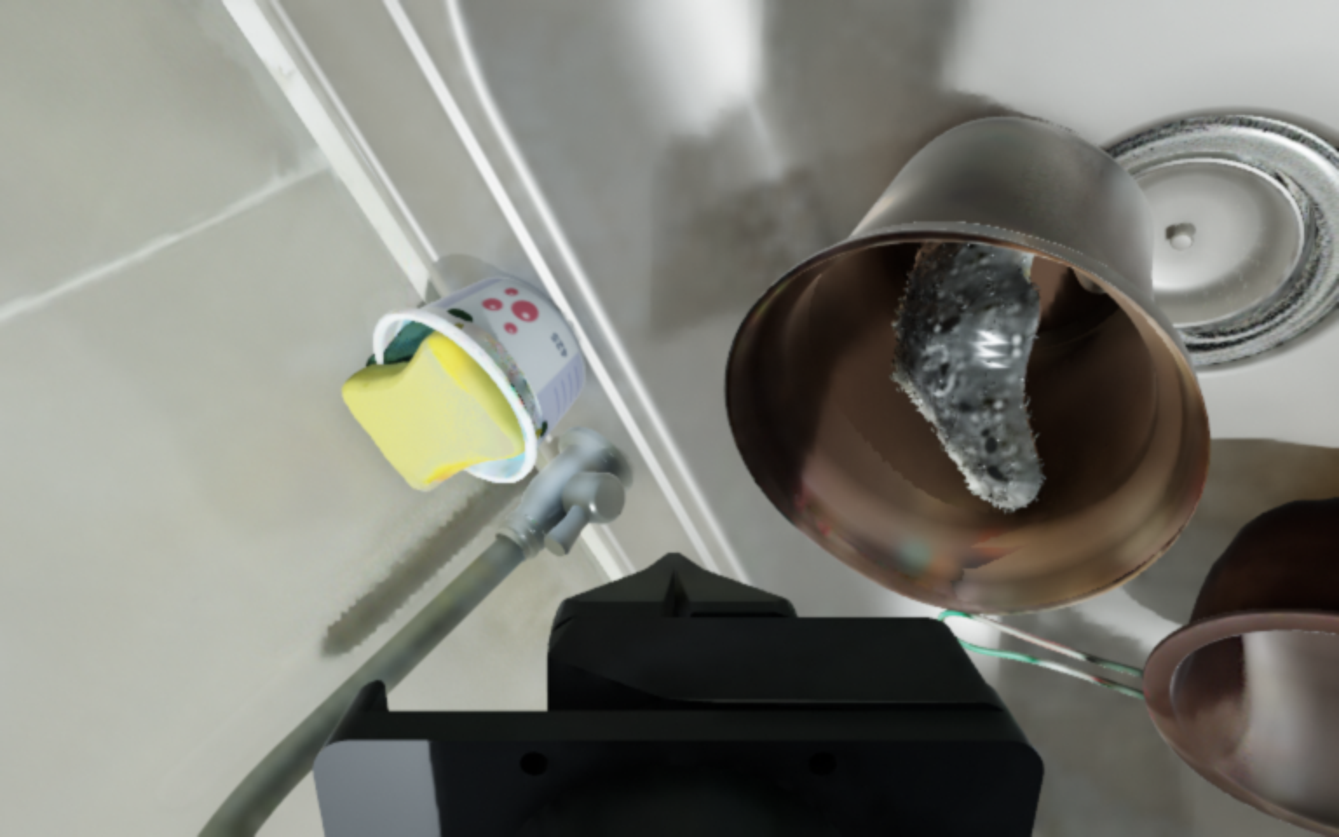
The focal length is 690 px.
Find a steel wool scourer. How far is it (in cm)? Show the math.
Location: (947, 332)
Opposite edges: (890, 378), (1025, 375)
Size in the image = sqrt((1025 - 890)^2 + (378 - 375)^2) = 135 px
Physical size: about 5.4 cm
Distance from the camera = focal length * physical size / size in the image = 690 * 5.4 / 135 = 27.6 cm
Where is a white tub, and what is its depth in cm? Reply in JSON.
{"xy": [548, 382], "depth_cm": 31.8}
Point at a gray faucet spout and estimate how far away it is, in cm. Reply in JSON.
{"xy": [227, 822], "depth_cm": 26.0}
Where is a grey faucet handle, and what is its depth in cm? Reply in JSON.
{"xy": [591, 490], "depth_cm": 34.9}
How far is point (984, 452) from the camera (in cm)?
25.8
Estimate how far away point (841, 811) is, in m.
0.098
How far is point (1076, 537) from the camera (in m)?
0.236
